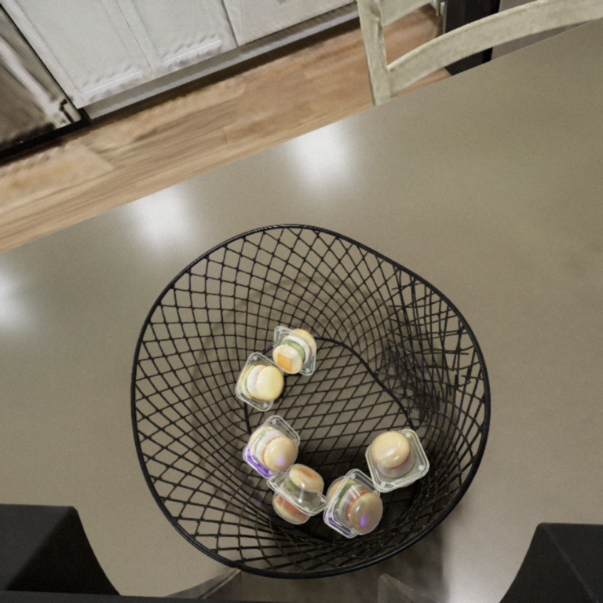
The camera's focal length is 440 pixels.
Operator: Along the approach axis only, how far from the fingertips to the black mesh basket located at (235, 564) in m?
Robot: Roughly 0.034 metres.
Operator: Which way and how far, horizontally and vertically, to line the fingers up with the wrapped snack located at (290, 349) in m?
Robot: Approximately 0.019 metres left and 0.001 metres up.
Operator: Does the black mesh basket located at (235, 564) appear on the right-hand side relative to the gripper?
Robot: no
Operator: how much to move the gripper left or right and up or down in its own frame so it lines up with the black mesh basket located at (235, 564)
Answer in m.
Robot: It's 0.032 metres left and 0.032 metres down in the gripper's frame.
